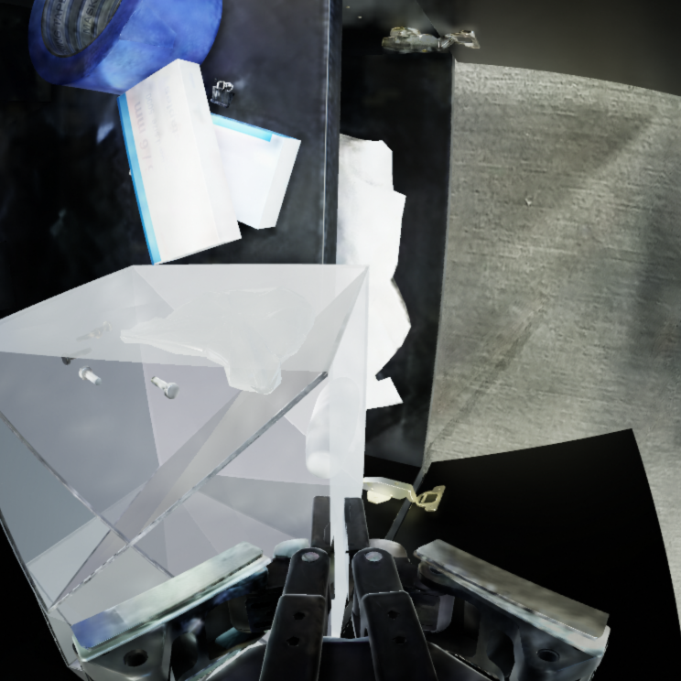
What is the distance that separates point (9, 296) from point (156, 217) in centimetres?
28.6

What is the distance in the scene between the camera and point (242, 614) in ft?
0.392

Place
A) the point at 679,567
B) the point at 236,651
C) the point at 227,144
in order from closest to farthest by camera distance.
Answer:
the point at 236,651, the point at 227,144, the point at 679,567

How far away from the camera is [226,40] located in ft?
0.823

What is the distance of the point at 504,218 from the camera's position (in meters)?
0.664

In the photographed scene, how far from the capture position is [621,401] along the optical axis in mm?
669

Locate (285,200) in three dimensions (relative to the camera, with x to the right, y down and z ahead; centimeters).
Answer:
(-3.2, -8.1, 26.8)

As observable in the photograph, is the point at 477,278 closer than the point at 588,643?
No

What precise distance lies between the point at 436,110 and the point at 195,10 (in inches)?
15.64

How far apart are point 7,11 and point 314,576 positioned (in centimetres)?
44.9

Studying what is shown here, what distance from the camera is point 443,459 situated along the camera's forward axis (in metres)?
0.820

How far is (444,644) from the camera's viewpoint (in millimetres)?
118

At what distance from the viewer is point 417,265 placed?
2.029 feet

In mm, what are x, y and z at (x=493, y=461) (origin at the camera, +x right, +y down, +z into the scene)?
(222, 177, 652)

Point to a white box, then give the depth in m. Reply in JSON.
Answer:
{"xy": [257, 196], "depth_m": 0.252}

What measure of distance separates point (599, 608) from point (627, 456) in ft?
0.843

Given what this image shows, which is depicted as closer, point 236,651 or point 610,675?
point 236,651

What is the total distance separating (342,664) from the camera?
0.090 m
